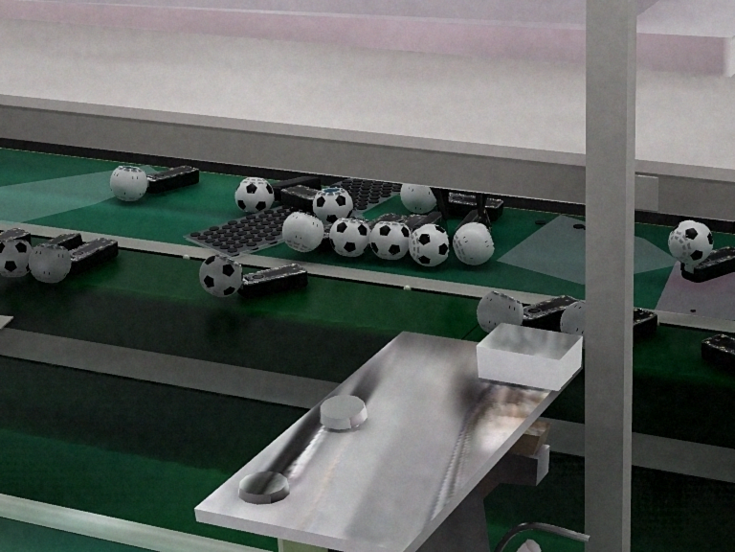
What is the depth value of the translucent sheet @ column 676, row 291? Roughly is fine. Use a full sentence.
The distance between the lens and the translucent sheet @ column 676, row 291 is 2.8 metres.
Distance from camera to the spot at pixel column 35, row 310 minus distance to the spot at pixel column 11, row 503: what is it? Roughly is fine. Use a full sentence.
The front-to-back separation from the spot at pixel column 11, row 503 back to the spot at pixel column 35, row 310 is 0.6 metres.
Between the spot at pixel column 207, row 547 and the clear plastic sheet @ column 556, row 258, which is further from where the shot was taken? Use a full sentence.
Of the clear plastic sheet @ column 556, row 258 and the spot at pixel column 207, row 547, the one farther from the camera is the clear plastic sheet @ column 556, row 258.
